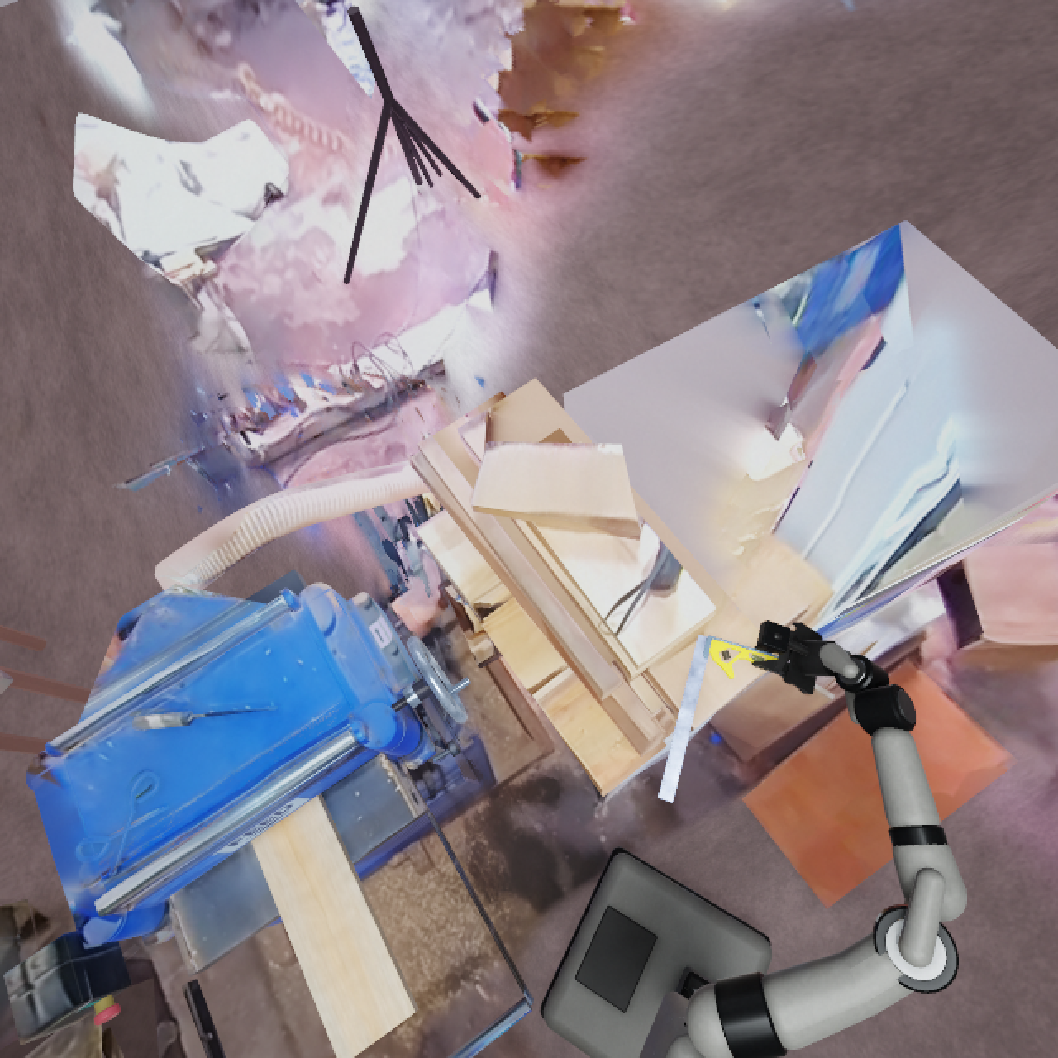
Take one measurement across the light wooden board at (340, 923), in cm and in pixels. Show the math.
Real span: about 16.5 cm
Edges: (292, 945), (373, 909)
Span in pixels = sqrt((373 - 292)^2 + (945 - 909)^2) = 89 px
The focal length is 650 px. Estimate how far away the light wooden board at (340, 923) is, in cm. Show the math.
Depth = focal length * real span / span in pixels = 650 * 16.5 / 89 = 120.5 cm
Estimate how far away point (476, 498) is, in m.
1.194
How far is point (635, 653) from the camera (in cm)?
108.7
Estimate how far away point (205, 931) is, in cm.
130.7
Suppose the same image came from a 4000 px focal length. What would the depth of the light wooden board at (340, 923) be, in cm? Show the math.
Depth = focal length * real span / span in pixels = 4000 * 16.5 / 89 = 741.6 cm
